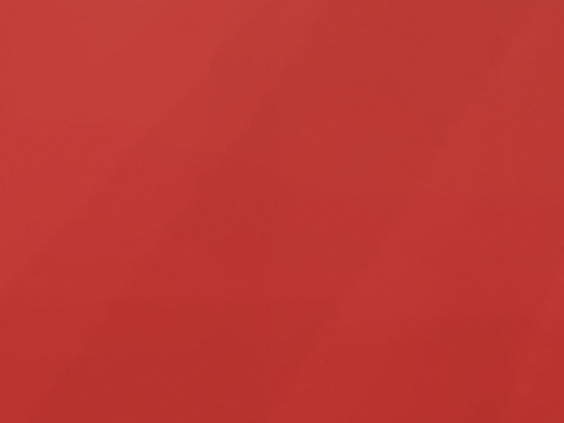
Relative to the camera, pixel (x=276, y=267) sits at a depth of 5.0 cm.
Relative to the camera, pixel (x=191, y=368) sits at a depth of 4.7 cm.
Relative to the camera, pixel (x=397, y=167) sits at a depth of 5.2 cm.
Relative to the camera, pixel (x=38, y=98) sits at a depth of 5.2 cm.
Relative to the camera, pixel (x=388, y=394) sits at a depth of 4.8 cm.
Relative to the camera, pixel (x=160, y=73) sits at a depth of 5.3 cm.
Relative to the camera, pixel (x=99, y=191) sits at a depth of 5.0 cm.
